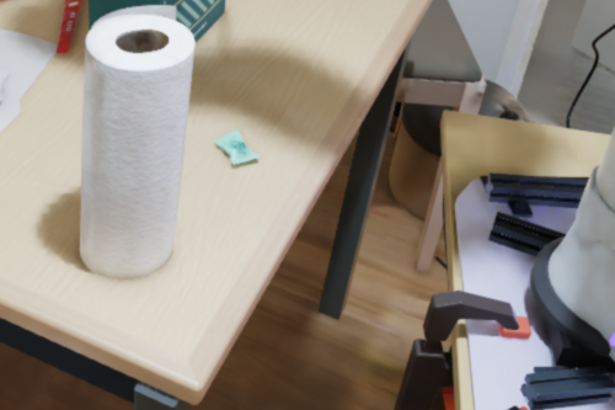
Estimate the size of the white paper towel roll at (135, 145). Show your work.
Actual size ≈ 29.4 cm
Edge pixels: (130, 279), (141, 6)
Size in pixels = sqrt((141 - 130)^2 + (279 - 6)^2) = 273 px
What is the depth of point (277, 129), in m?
1.328
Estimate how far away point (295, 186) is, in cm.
124.3
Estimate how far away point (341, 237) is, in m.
1.970
